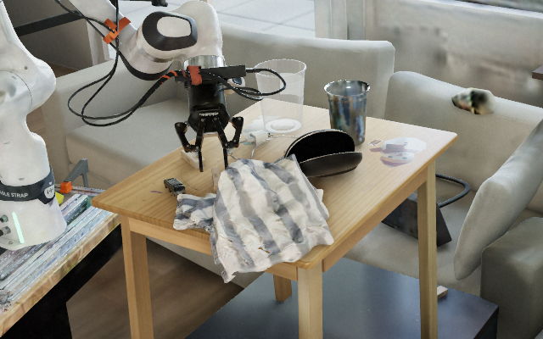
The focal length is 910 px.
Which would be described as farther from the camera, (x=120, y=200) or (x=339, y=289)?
(x=339, y=289)

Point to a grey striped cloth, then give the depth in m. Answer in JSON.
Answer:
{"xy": [251, 186], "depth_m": 1.630}

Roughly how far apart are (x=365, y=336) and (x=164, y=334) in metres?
0.952

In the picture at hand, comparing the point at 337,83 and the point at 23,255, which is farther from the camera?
the point at 23,255

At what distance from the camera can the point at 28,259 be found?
2019 millimetres

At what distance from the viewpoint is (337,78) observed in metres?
3.283

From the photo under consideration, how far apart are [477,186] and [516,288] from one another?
77.7 centimetres

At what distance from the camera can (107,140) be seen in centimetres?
352.6

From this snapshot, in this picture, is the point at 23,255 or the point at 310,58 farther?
the point at 310,58

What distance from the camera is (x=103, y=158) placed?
136.67 inches

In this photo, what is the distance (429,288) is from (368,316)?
269 millimetres

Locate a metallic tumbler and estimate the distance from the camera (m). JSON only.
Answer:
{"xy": [349, 120], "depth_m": 1.887}

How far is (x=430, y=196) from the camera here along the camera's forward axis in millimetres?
1974

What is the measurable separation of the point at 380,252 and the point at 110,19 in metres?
1.138

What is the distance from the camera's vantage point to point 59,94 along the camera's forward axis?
360.2 centimetres

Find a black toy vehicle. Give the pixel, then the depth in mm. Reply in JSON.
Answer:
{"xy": [168, 184], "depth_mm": 1771}

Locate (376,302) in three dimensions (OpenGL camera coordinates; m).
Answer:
(0.269, -0.341, -2.351)

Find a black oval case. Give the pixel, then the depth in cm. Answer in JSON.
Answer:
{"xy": [316, 147], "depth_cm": 181.2}

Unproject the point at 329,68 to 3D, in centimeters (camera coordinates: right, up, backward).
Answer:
(21.0, 36.6, -330.2)

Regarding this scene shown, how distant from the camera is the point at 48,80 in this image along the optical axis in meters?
2.008

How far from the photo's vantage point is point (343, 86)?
1.940 metres
